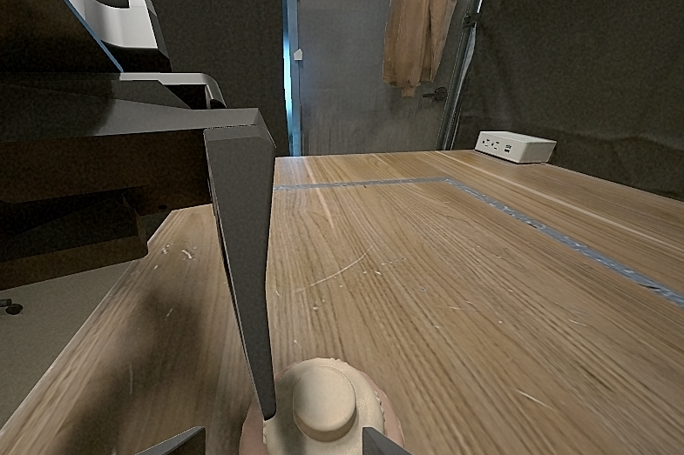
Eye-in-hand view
> Tell me the sideways distance I'd have to cover to line up with the spot at pixel x=98, y=415. Write numbers in words.
One hundred seven millimetres left
> Left or right of the claw is the spot at pixel x=281, y=244?
Left
> Forward distance along the approach axis, fingertips to the spot at pixel x=281, y=244? Write numbers in words.
Two hundred nineteen millimetres
> For the hand to aim right at the spot at pixel x=281, y=244, up or down according to its camera?
Up
> how far in front of the tool tip is the spot at pixel x=98, y=415, along the approach
Write numbers in words.
Seventy-four millimetres
